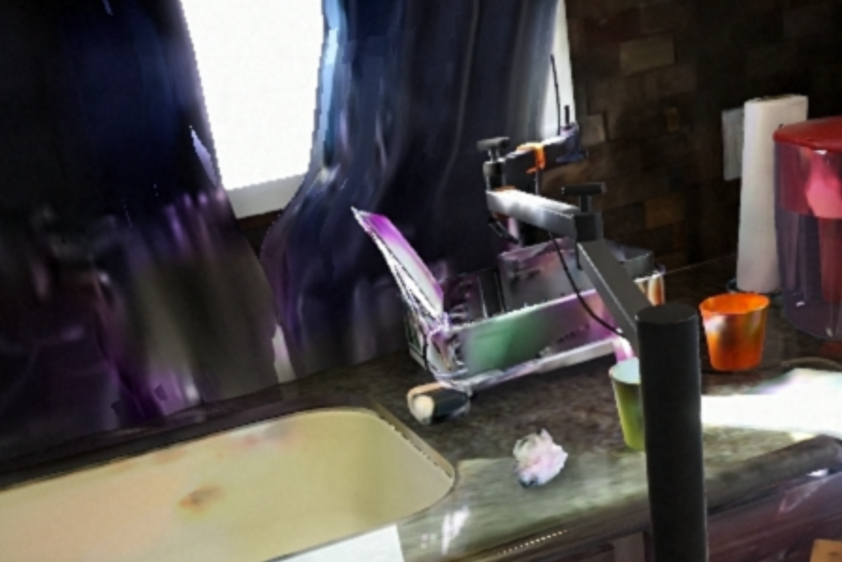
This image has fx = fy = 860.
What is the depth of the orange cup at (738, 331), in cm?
103.5
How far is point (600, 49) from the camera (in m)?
1.341
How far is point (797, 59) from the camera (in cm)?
145.1
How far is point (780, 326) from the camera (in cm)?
120.8
